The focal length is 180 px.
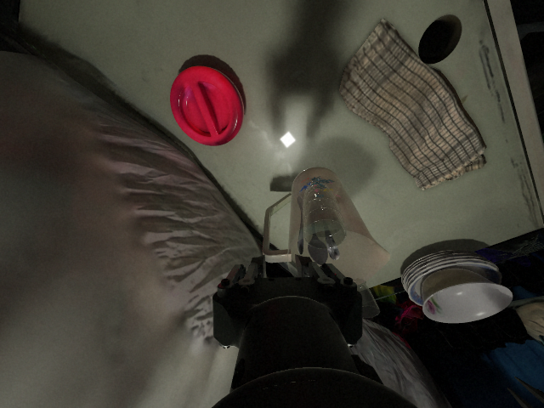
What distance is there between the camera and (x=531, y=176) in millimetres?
394

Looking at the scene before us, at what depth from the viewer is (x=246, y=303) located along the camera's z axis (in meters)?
0.103

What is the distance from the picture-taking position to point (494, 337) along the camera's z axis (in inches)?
34.62

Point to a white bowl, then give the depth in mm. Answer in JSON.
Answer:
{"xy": [468, 305], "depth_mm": 505}

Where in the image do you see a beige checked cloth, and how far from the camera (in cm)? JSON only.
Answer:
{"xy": [425, 124], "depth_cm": 35.5}

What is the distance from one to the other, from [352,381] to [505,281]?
1.563 metres

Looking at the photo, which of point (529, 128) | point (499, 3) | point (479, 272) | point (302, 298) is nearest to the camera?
point (302, 298)

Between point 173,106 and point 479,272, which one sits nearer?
point 173,106

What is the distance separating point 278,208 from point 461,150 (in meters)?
0.398

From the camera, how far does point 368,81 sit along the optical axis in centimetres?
32.7

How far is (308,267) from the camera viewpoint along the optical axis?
0.522 ft

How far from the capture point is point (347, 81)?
1.083ft

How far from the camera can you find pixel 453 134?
0.360 m

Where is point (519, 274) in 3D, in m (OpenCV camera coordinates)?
(1.275, 0.365, 0.931)

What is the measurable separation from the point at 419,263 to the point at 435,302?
0.146 meters

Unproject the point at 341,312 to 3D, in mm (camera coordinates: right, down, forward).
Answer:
(38, 59, 98)

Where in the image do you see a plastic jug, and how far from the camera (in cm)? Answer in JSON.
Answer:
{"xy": [314, 201], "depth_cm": 30.0}

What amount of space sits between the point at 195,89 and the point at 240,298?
0.352 metres

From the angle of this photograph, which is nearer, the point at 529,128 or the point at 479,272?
the point at 529,128

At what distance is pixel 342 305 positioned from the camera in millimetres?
102
